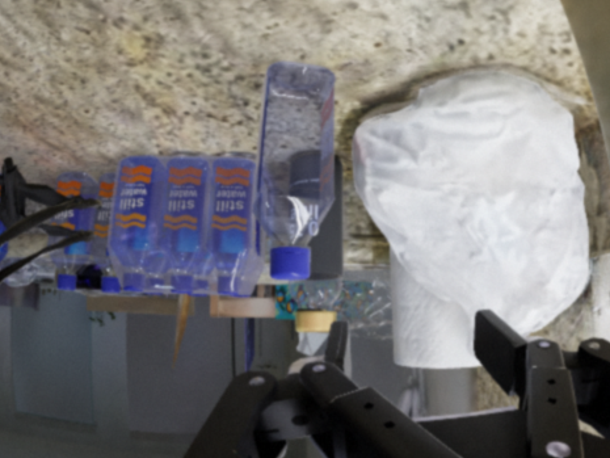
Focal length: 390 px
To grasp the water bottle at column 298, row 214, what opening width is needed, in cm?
I'd say 5.8 cm.
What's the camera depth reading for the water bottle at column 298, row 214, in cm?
28.1 cm, roughly.
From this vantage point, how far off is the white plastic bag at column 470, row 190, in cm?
Roughly 30.9 cm.
